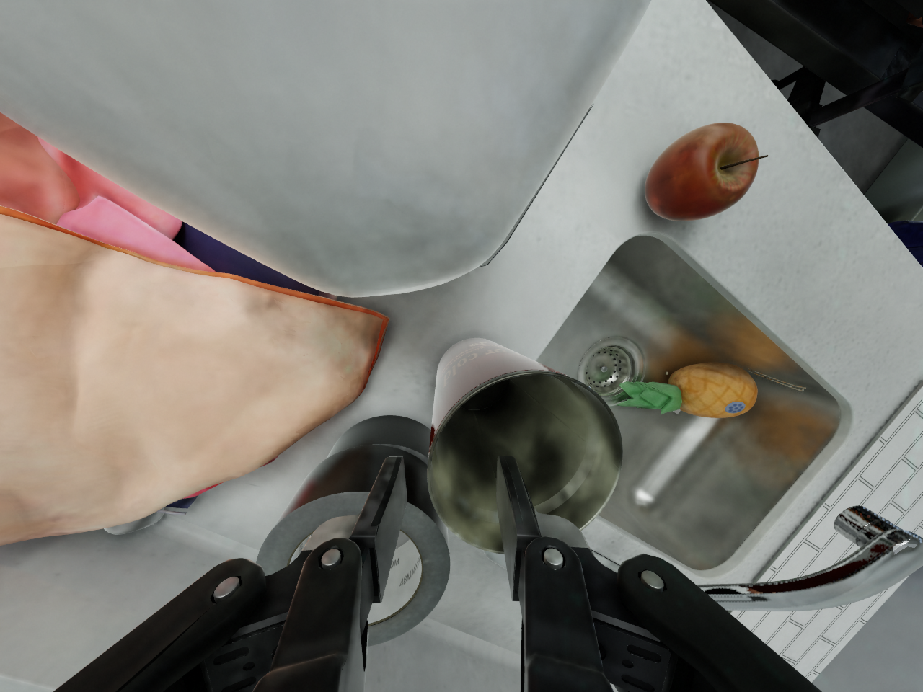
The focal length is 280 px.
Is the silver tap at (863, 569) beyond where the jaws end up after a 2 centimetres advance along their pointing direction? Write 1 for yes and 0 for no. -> 1
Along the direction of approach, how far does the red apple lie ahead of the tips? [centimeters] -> 11.8
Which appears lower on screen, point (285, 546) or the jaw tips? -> point (285, 546)
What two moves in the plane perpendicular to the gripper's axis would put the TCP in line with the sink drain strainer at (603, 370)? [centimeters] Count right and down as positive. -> (23.8, 5.9)
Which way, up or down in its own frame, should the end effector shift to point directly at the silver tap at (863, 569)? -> down
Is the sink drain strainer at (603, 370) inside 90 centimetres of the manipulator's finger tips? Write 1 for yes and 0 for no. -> 1
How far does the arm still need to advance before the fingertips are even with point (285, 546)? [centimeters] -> 3.5
